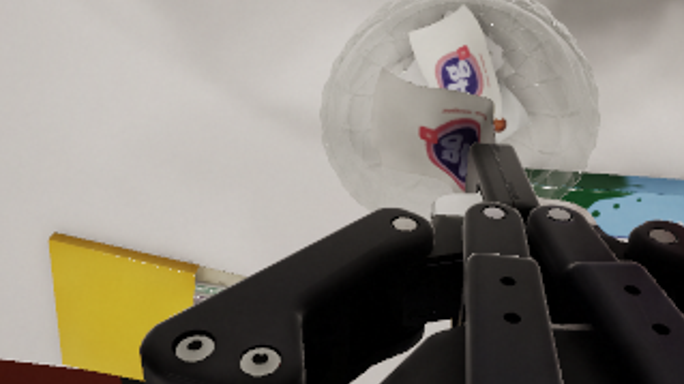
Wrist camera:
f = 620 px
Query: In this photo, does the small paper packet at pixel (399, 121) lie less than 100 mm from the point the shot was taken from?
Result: nope
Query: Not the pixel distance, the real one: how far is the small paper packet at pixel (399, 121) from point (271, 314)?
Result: I'd say 101 mm.
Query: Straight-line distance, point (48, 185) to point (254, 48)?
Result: Estimated: 168 mm.
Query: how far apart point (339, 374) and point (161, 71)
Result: The distance is about 267 mm.
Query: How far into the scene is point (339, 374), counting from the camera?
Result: About 113 mm from the camera.
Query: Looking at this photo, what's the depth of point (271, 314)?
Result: 94 mm.
